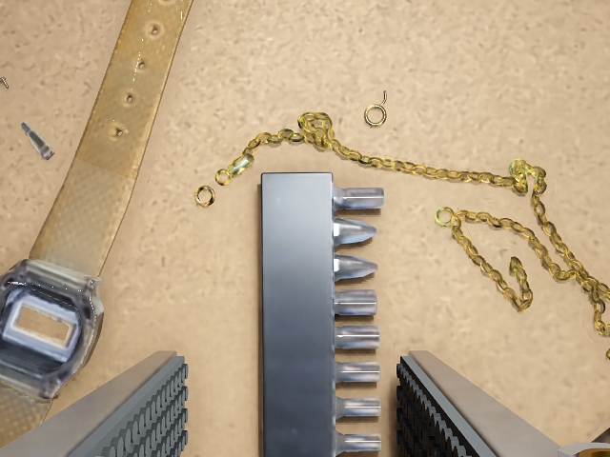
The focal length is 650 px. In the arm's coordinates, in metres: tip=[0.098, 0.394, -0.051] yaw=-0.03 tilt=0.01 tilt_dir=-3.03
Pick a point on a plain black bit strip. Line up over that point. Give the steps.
Plain black bit strip: pixel (286, 392)
Spot straight below the gripper: (293, 392)
Error right in the image ≈ -0.002 m
Error up in the image ≈ 0.000 m
Image right, in the arm's axes = (cos(yaw), sin(yaw)) = (cos(-0.03), sin(-0.03)) = (1.000, -0.030)
Image up, in the arm's axes = (-sin(yaw), cos(yaw)) = (0.030, 1.000)
Move = error right × image right + error up × image up = -0.002 × (1.000, -0.030) + 0.000 × (0.030, 1.000) = (-0.002, 0.000) m
New position = tip + move = (0.098, 0.394) + (-0.002, 0.000) = (0.096, 0.394) m
Length of the move = √((-0.002)² + 0.000²) = 0.002 m
Lined up to begin with (within 0.02 m)? 0.002 < 0.02, so yes
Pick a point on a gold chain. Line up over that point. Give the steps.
Gold chain: pixel (235, 166)
Spot straight below the gripper: (293, 392)
Error right in the image ≈ -0.015 m
Error up in the image ≈ 0.054 m
Image right, in the arm's axes = (cos(yaw), sin(yaw)) = (cos(-0.03), sin(-0.03)) = (1.000, -0.030)
Image up, in the arm's axes = (-sin(yaw), cos(yaw)) = (0.030, 1.000)
Move = error right × image right + error up × image up = -0.015 × (1.000, -0.030) + 0.054 × (0.030, 1.000) = (-0.013, 0.054) m
New position = tip + move = (0.098, 0.394) + (-0.013, 0.054) = (0.085, 0.448) m
Length of the move = √((-0.013)² + 0.054²) = 0.056 m
Lined up to begin with (within 0.02 m)? 0.056 ≥ 0.02, so no
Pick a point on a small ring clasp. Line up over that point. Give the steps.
Small ring clasp: pixel (380, 123)
Spot straight below the gripper: (293, 392)
Error right in the image ≈ 0.021 m
Error up in the image ≈ 0.064 m
Image right, in the arm's axes = (cos(yaw), sin(yaw)) = (cos(-0.03), sin(-0.03)) = (1.000, -0.030)
Image up, in the arm's axes = (-sin(yaw), cos(yaw)) = (0.030, 1.000)
Move = error right × image right + error up × image up = 0.021 × (1.000, -0.030) + 0.064 × (0.030, 1.000) = (0.023, 0.063) m
New position = tip + move = (0.098, 0.394) + (0.023, 0.063) = (0.121, 0.457) m
Length of the move = √(0.023² + 0.063²) = 0.067 m
Lined up to begin with (within 0.02 m)? 0.067 ≥ 0.02, so no
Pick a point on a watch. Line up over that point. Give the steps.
Watch: pixel (96, 187)
Spot straight below the gripper: (293, 392)
Error right in the image ≈ -0.048 m
Error up in the image ≈ 0.049 m
Image right, in the arm's axes = (cos(yaw), sin(yaw)) = (cos(-0.03), sin(-0.03)) = (1.000, -0.030)
Image up, in the arm's axes = (-sin(yaw), cos(yaw)) = (0.030, 1.000)
Move = error right × image right + error up × image up = -0.048 × (1.000, -0.030) + 0.049 × (0.030, 1.000) = (-0.047, 0.050) m
New position = tip + move = (0.098, 0.394) + (-0.047, 0.050) = (0.051, 0.444) m
Length of the move = √((-0.047)² + 0.050²) = 0.069 m
Lined up to begin with (within 0.02 m)? 0.069 ≥ 0.02, so no
